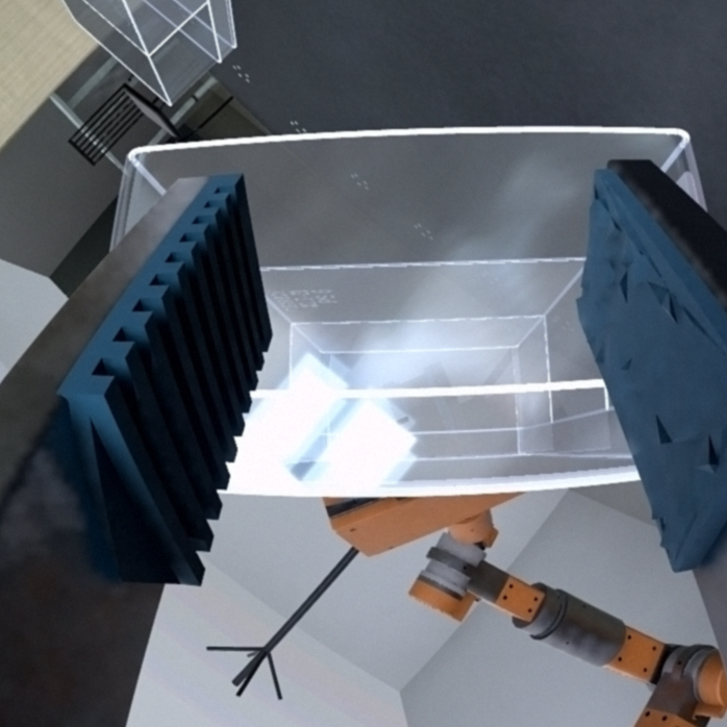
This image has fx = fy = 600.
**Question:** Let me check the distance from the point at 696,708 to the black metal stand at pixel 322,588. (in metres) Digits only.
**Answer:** 1.105

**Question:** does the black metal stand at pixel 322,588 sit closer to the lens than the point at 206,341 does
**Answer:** No.

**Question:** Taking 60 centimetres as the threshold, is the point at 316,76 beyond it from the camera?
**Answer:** No.

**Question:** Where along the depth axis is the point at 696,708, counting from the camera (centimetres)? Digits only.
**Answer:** 48.1

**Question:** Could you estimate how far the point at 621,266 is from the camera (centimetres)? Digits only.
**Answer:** 5.9

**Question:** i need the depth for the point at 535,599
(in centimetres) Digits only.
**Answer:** 52.3

